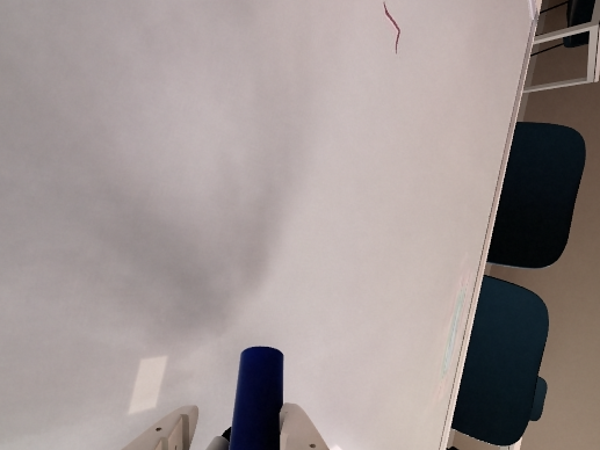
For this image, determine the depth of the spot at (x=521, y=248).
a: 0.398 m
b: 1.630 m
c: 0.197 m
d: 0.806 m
d
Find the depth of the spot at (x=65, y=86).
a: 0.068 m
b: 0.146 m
a
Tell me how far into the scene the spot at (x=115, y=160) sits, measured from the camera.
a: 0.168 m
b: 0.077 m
b
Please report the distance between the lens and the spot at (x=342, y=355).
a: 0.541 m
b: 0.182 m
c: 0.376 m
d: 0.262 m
b
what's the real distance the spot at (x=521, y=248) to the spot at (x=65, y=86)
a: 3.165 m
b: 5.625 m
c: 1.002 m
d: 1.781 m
c
